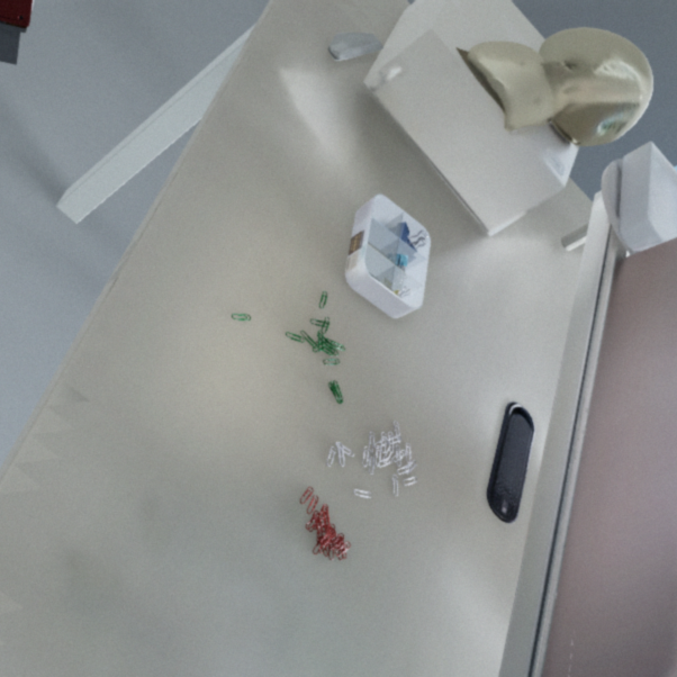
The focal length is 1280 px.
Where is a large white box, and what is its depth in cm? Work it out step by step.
Position in the image: (476, 152)
Endpoints: (409, 6), (559, 191)
Apparent size = sqrt((559 - 409)^2 + (191 - 6)^2) = 238 px
Actual size ≈ 37.5 cm
Distance from the camera = focal length * actual size / apparent size = 1280 * 37.5 / 238 = 201.7 cm
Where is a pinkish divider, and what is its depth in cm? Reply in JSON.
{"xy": [667, 339], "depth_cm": 169.3}
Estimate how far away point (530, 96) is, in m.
1.865
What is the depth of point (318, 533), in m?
1.469
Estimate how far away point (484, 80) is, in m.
1.793
